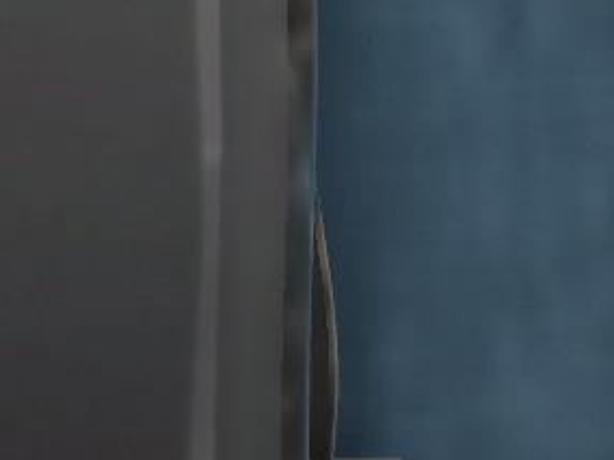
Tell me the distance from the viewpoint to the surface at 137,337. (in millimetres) 106 mm
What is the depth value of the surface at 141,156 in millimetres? 108 mm
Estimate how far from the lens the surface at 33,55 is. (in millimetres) 109 mm
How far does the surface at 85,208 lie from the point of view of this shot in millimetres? 107 mm
